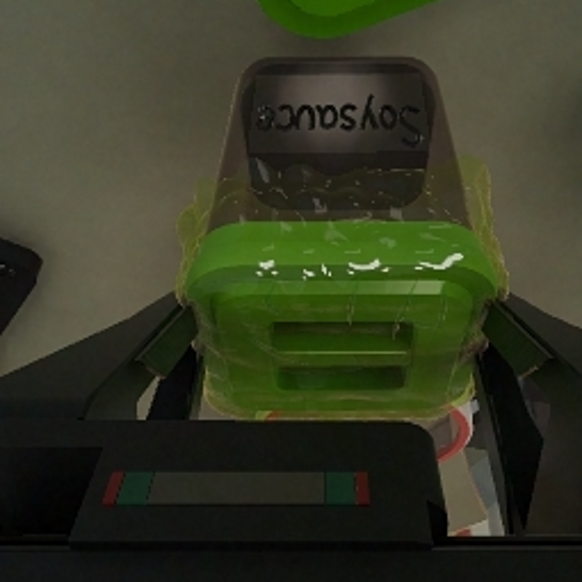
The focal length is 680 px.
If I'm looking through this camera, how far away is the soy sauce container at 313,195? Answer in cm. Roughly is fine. 15 centimetres.
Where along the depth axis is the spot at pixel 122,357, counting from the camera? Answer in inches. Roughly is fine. 5 inches.
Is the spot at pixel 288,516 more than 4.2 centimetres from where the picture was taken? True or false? True.
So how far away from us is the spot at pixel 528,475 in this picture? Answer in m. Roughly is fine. 0.15 metres.
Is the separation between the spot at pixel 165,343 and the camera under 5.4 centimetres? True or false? False.
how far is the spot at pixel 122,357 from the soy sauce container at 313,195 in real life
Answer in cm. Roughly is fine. 6 centimetres.
